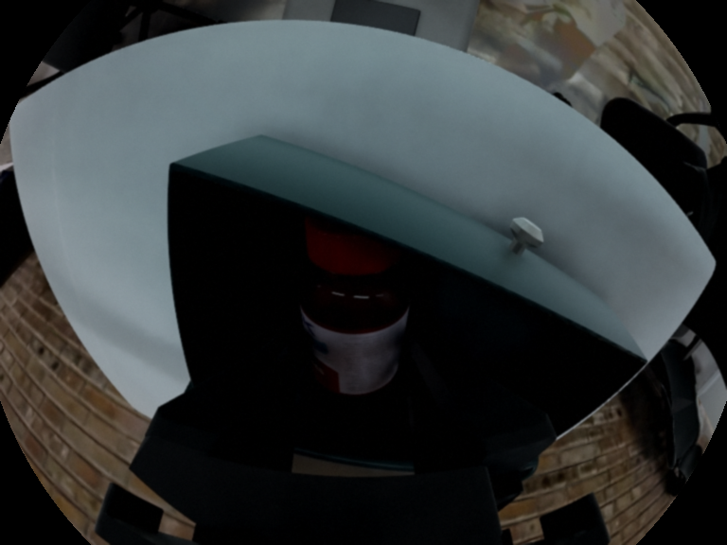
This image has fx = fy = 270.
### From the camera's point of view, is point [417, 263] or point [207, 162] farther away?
point [417, 263]

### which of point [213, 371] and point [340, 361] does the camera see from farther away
point [213, 371]

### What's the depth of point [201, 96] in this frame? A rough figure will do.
3 in

